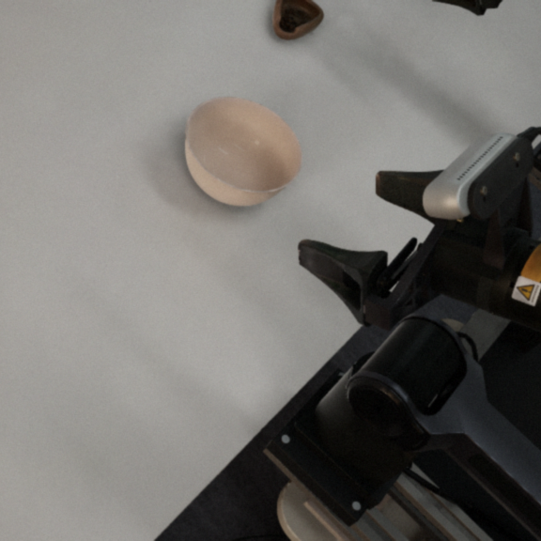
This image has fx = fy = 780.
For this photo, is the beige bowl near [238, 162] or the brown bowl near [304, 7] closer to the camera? The beige bowl.
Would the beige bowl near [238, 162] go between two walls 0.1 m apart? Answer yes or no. No.
